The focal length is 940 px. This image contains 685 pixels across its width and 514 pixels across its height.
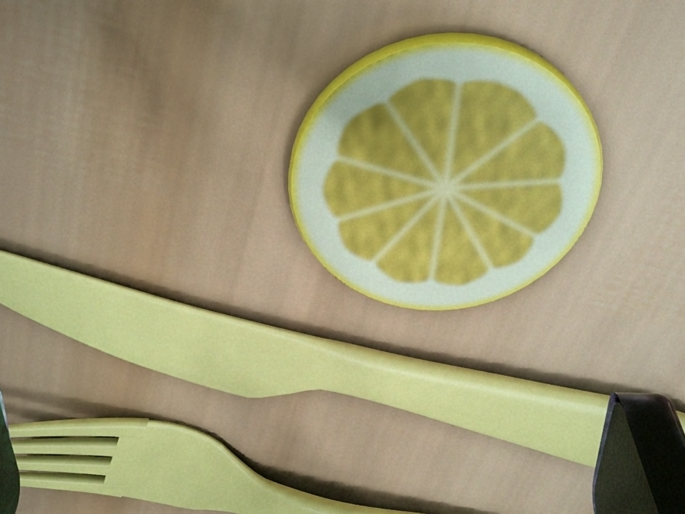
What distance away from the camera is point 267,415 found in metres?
0.21

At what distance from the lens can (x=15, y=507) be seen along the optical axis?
131mm

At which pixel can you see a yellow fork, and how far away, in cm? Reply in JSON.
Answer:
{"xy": [173, 450], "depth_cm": 21.6}

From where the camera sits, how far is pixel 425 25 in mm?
161

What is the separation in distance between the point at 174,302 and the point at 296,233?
29mm

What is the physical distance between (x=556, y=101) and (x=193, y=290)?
0.268ft

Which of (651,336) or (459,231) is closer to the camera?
(459,231)

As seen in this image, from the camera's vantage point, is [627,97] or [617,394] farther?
[627,97]

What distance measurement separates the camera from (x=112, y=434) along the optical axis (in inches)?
8.27

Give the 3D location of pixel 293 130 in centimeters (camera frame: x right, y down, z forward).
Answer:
(-0.9, -2.3, 17.3)

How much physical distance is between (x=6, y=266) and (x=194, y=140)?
46 mm

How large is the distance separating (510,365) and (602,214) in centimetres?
4.2

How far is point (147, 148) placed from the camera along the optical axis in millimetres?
175

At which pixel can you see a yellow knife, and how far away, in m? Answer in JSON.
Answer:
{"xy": [123, 321], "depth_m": 0.193}

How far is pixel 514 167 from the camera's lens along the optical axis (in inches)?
6.83

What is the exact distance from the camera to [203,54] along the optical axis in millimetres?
164

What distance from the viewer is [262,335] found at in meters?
0.19

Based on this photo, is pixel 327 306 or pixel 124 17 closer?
pixel 124 17

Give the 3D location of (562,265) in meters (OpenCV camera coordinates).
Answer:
(0.045, 0.002, 0.191)
